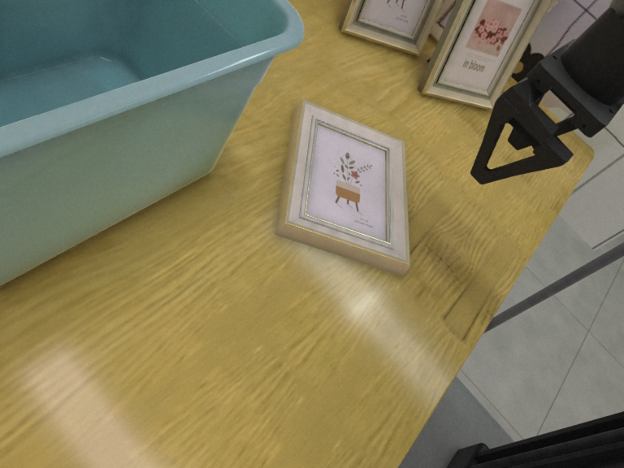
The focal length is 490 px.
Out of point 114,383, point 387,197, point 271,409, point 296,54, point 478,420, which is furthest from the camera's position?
point 478,420

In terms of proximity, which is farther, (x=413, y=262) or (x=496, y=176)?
(x=413, y=262)

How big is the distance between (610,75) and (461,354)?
0.944 feet

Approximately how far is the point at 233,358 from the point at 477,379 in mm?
1235

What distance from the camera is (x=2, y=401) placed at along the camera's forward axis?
1.044 ft

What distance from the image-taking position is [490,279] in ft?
1.899

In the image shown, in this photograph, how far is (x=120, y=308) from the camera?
0.382m

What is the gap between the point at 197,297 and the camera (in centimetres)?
41.3

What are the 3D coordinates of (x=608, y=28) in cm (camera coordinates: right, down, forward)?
(20.4, -14.1, 33.6)

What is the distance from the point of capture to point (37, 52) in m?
0.449

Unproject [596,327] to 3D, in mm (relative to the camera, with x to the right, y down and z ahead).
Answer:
(1059, 346, 1816)

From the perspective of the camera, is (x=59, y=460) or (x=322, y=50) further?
(x=322, y=50)

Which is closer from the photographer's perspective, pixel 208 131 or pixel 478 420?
pixel 208 131

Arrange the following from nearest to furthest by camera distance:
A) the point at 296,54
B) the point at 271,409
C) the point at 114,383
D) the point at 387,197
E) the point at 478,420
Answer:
the point at 114,383
the point at 271,409
the point at 387,197
the point at 296,54
the point at 478,420

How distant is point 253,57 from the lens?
1.089 feet

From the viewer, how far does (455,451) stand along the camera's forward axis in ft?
3.458

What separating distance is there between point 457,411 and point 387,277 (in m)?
0.742

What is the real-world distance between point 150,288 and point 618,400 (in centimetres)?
179.2

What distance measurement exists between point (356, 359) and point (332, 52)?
1.486 feet

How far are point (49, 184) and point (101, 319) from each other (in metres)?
0.123

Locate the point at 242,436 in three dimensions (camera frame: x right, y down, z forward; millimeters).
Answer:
(-52, 153, 368)

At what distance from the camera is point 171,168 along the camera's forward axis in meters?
0.405

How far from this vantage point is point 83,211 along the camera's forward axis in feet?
1.155
